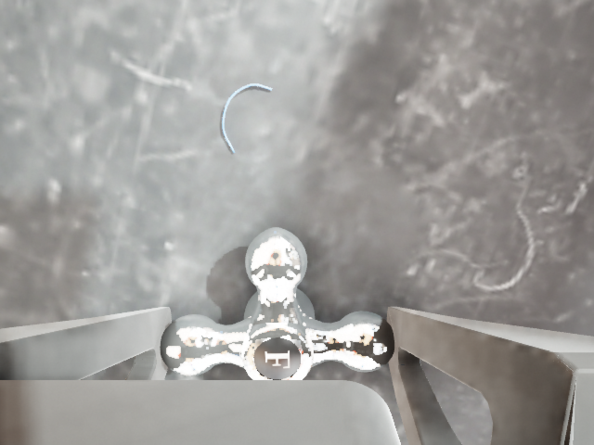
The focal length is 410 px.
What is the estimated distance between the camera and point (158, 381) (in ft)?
0.141

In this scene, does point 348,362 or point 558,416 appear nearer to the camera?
point 558,416

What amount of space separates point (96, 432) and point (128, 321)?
5.8 cm

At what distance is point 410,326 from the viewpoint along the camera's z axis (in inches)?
3.86

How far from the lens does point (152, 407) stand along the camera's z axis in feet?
0.133

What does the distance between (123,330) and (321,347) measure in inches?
2.00

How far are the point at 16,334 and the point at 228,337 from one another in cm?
5.6

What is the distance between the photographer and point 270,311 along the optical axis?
108mm

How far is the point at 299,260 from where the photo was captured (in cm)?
10.5

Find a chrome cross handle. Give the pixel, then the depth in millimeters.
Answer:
(279, 323), 108 millimeters

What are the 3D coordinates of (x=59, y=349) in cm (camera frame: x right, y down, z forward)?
(-4.0, 2.1, 6.8)

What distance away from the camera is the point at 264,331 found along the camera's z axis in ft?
0.350

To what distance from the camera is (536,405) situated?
0.051m

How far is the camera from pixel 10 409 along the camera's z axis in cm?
4.0

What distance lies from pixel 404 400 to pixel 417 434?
0.033ft

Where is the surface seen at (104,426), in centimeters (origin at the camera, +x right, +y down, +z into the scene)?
(-1.8, 2.0, 3.9)

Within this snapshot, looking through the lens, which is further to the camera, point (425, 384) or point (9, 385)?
point (425, 384)

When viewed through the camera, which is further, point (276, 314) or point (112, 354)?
point (276, 314)
